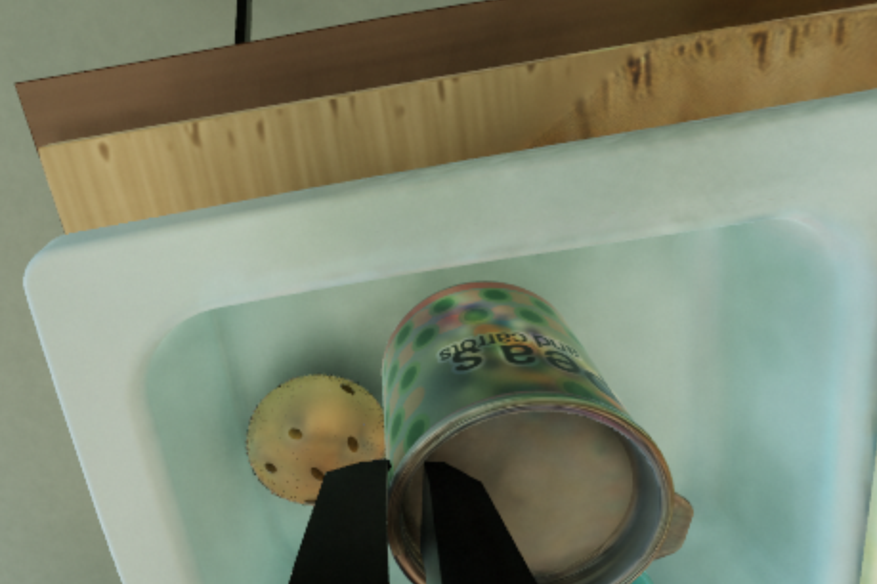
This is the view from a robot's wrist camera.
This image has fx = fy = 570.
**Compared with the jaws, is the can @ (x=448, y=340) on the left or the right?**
My answer: right.

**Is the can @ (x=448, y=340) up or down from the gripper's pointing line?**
Move up.

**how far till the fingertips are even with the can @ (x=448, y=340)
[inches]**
Something like 1.0 in.

